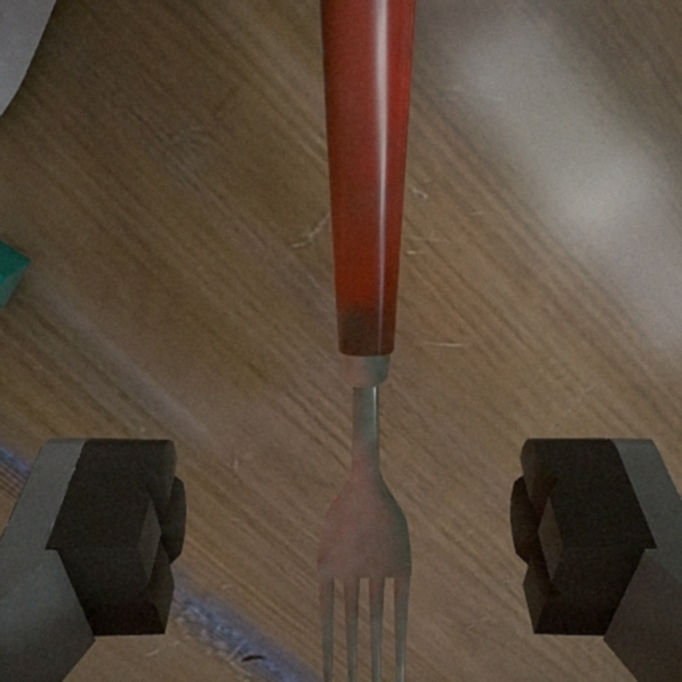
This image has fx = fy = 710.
- How far does the fork at (358, 88) lie from the point of view of this shot? Tell me briefly.
- Somewhere near 4.6 in.
- Pixel (103, 68) is how far from the camera? Tell me briefly.
- Roughly 10.1 in from the viewpoint.
- Who is nearer to the camera, pixel (409, 196) or pixel (167, 548)? Answer in a sentence.
- Pixel (167, 548) is closest.
- I'd like the distance from the camera to pixel (139, 261). Answer in a sentence.
- Pixel (139, 261) sits about 11.1 in away.
- closest to cam between pixel (89, 618) and pixel (400, 281)? Tell me briefly.
- Pixel (89, 618).
- Estimate the camera's range to pixel (185, 235). Answer in a sentence.
- The camera is 11.0 in from pixel (185, 235).
